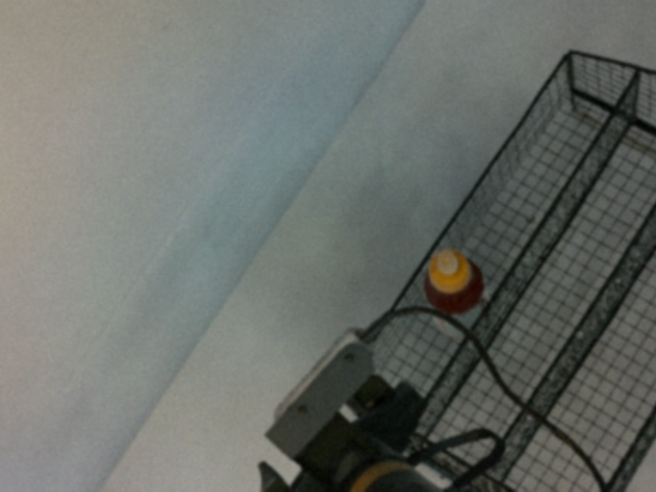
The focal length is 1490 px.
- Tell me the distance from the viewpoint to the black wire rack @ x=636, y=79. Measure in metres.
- It's 1.22 m away.
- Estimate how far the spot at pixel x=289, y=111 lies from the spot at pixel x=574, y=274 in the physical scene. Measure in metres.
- That's roughly 0.29 m.
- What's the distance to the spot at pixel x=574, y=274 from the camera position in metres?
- I'd say 1.33 m.
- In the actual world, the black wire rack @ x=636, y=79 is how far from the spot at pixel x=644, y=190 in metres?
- Straight line: 0.16 m.
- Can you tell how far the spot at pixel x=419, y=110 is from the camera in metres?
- Depth: 1.41 m.
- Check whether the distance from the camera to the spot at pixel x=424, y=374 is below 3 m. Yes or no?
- yes
